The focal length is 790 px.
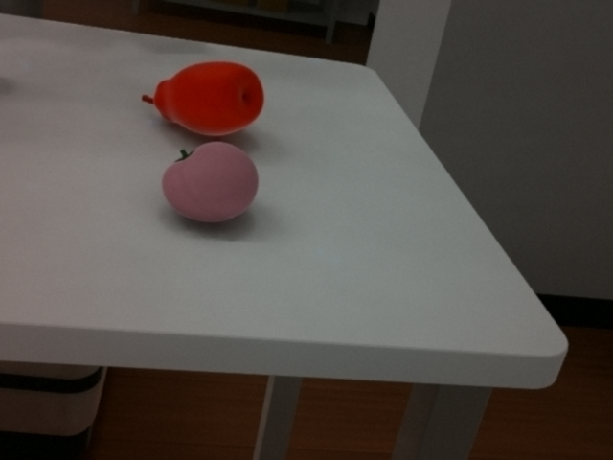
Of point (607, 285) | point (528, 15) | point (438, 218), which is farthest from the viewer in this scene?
point (607, 285)

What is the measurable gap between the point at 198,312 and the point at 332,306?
0.082 meters

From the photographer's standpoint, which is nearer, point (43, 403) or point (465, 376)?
point (465, 376)

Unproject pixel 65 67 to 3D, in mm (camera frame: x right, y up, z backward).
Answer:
(-235, 158, -777)

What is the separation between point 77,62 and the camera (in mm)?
796

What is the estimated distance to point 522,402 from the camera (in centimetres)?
168.1

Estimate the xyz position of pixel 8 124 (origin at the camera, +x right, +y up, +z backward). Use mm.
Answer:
(-236, 84, -630)

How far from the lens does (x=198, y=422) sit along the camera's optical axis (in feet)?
4.758

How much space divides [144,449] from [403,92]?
97.1cm

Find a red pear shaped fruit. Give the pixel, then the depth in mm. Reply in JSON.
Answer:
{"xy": [207, 84], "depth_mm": 633}

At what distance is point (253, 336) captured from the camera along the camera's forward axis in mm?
433

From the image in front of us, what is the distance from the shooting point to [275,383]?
1.122 metres

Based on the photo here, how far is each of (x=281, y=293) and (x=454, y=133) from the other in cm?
130.8

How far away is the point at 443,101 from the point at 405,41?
0.242 m

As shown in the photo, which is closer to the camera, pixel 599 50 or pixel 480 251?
pixel 480 251

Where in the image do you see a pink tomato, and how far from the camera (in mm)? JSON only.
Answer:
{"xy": [207, 180], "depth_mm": 520}

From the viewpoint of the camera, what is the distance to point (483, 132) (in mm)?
1726

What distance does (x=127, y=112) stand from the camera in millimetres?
699

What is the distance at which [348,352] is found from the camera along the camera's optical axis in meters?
0.446
